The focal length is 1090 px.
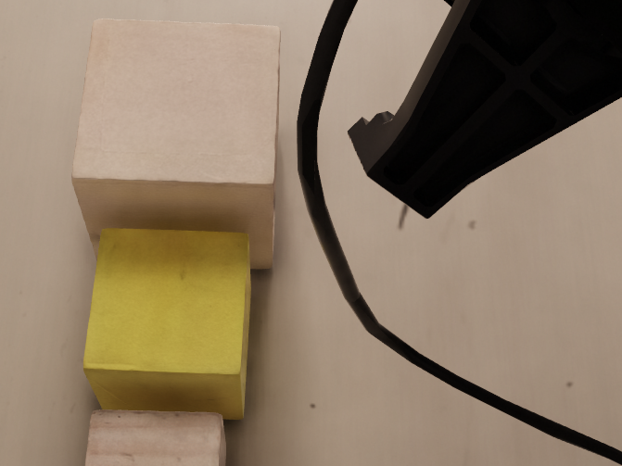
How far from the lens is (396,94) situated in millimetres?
546

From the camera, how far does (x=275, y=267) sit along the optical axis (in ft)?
1.646

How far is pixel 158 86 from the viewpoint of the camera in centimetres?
44.8

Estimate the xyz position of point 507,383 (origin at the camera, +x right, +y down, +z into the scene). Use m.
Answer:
(0.086, 0.066, 0.480)

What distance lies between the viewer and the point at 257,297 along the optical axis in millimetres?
495

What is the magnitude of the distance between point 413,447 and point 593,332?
0.323 feet

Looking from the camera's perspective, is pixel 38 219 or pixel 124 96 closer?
pixel 124 96

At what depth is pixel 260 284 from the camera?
49.7 cm

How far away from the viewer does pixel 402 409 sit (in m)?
0.473

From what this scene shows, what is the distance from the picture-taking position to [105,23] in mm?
462

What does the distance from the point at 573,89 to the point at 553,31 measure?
0.74 inches

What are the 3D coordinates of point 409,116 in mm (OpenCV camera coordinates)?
(20, -24, 227)

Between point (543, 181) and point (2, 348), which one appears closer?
point (2, 348)

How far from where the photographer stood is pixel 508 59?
0.741 ft

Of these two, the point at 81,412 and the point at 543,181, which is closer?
the point at 81,412

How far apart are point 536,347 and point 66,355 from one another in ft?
0.683

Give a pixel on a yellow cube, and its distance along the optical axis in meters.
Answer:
[145, 311], 0.425 meters

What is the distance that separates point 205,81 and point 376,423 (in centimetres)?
16.3
